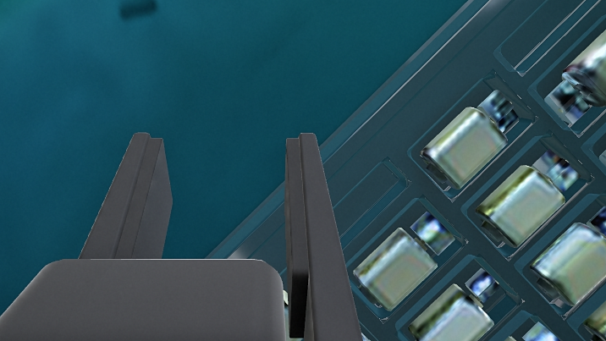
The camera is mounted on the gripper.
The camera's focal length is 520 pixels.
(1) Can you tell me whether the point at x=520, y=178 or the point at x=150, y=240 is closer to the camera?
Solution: the point at x=150, y=240
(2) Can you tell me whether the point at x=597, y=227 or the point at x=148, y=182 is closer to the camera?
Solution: the point at x=148, y=182
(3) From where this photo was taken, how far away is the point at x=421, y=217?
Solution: approx. 0.202 m
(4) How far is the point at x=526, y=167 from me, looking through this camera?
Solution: approx. 0.199 m
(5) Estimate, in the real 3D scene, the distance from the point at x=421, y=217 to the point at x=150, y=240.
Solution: approx. 0.119 m
